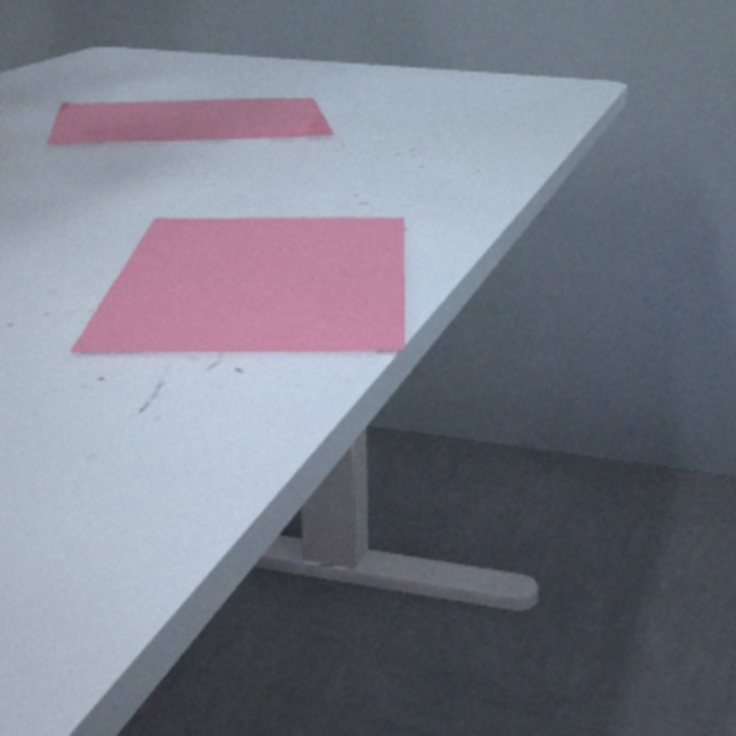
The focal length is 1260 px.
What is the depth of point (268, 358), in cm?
78.9
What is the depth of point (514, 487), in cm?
228.7
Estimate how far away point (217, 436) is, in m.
0.69
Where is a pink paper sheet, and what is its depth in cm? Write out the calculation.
Location: (287, 123)
Edges: (53, 123), (325, 116)
Apparent span = √((325 - 53)² + (123 - 116)²) = 272 px
Real span ≈ 29.9 cm
Depth = focal length × real span / apparent span = 1260 × 29.9 / 272 = 138.5 cm
